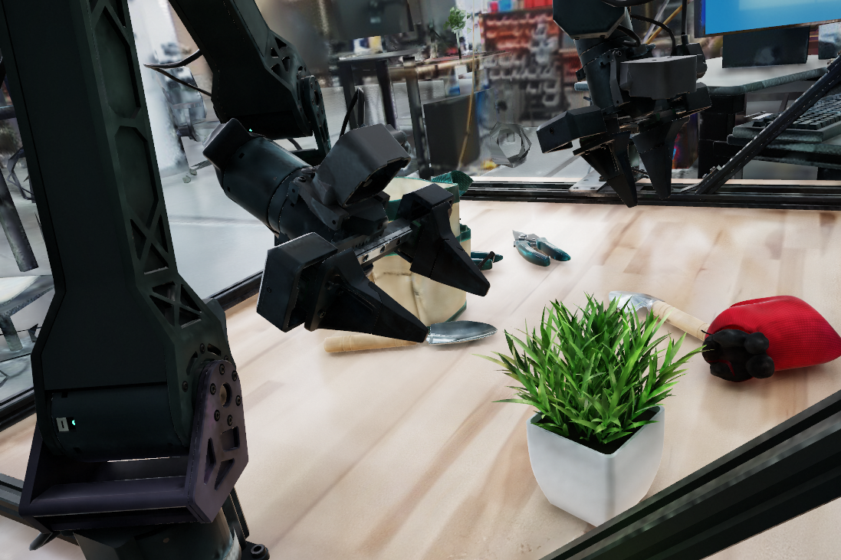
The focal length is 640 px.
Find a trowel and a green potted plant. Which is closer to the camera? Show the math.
Trowel: at (450, 335), depth: about 67.5 cm
Green potted plant: at (567, 440), depth: about 38.5 cm
Depths: 38.5 < 67.5
Answer: green potted plant
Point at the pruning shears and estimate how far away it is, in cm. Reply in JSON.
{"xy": [537, 258], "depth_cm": 83.4}
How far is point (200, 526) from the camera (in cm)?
31.4
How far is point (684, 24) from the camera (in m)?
0.589
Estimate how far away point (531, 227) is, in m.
1.003
